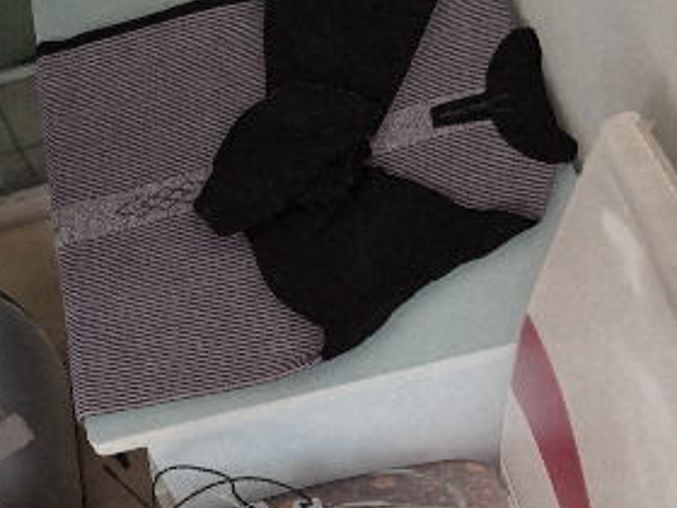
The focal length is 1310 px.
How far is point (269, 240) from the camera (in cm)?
125.8
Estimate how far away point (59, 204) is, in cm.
134.8
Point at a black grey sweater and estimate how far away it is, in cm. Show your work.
Location: (209, 187)
Edge pixels: (55, 235), (553, 107)
Size in pixels = √((553 − 55)² + (235 − 107)²) = 514 px
Real size ≈ 50.5 cm
Depth = focal length × real size / size in pixels = 1310 × 50.5 / 514 = 128.7 cm
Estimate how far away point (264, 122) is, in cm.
132.3
